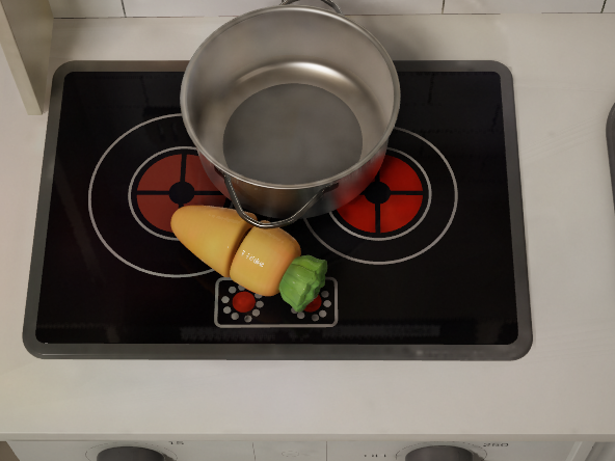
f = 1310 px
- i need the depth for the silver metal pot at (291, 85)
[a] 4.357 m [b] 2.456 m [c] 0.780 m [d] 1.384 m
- c
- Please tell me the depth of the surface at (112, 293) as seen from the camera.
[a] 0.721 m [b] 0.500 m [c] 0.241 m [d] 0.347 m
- a
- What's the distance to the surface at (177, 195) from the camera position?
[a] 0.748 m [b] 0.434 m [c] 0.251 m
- a
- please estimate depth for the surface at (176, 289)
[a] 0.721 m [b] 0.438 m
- a
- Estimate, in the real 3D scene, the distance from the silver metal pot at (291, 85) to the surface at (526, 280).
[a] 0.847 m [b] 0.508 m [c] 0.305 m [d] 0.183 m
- d
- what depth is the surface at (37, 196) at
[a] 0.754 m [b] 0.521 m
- a
